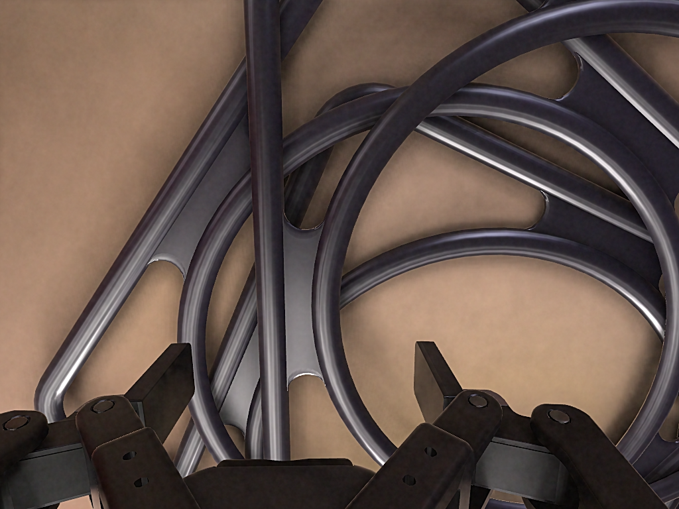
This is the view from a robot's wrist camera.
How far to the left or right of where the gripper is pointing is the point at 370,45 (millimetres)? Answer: About 29 millimetres right.
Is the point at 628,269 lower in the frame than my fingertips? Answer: No.
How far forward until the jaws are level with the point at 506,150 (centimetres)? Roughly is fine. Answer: Approximately 4 centimetres.
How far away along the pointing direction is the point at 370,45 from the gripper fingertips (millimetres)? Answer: Estimated 46 millimetres.
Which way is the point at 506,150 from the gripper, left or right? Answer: For the point at 506,150, it's right.
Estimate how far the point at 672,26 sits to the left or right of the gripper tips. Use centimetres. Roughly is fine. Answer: Close to 15 centimetres right.
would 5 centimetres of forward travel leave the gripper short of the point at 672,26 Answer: No
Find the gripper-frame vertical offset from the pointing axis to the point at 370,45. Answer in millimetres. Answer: Shift 129 millimetres up.
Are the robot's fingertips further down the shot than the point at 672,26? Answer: Yes.
